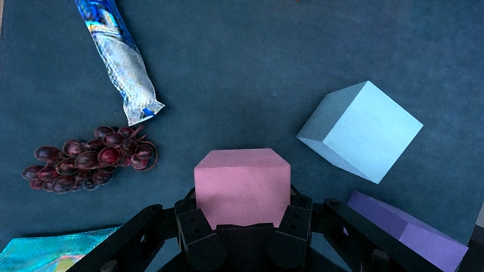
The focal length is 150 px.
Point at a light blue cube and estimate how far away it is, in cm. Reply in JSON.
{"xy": [346, 130], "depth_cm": 13.8}
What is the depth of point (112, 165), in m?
0.181
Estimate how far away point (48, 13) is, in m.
0.187
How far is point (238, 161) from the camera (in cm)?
12.0
